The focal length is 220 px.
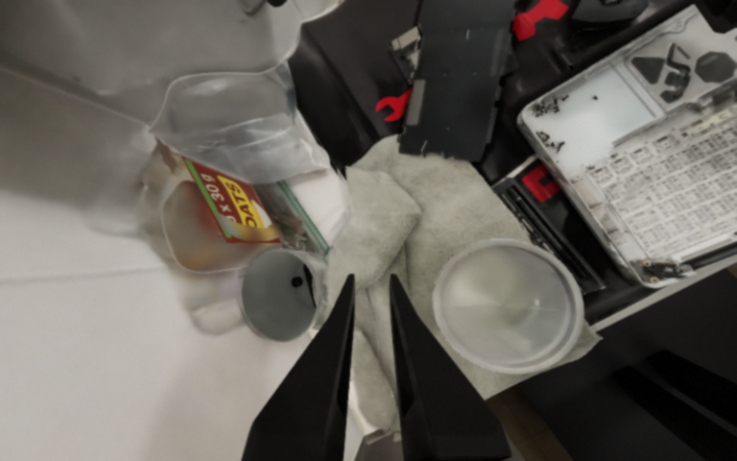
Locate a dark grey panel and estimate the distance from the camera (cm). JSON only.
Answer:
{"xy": [444, 122], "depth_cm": 29.3}

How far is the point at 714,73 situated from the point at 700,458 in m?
0.963

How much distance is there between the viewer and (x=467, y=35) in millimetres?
287

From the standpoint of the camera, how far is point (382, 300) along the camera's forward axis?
292mm

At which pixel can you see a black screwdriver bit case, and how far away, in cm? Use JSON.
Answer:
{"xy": [578, 264], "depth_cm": 25.0}

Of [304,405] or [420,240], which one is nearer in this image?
[304,405]

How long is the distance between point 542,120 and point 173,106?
47.5 cm

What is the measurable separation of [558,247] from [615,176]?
92 millimetres

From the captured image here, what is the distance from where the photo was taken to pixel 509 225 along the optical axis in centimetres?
26.2

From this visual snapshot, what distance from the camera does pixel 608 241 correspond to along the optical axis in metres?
0.231

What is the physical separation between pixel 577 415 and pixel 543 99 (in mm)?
890

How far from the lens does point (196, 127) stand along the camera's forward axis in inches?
11.51

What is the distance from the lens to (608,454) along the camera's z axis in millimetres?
619

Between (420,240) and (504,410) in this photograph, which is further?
(504,410)

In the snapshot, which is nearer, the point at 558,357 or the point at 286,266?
the point at 558,357

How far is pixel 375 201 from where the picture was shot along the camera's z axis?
0.293 metres

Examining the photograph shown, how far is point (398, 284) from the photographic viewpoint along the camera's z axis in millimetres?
113

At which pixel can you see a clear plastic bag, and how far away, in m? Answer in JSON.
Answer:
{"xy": [260, 132], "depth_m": 0.311}

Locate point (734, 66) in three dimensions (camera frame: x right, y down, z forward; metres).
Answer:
(0.356, -0.159, 0.214)

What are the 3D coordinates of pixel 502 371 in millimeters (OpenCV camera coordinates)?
(117, 123, 193)
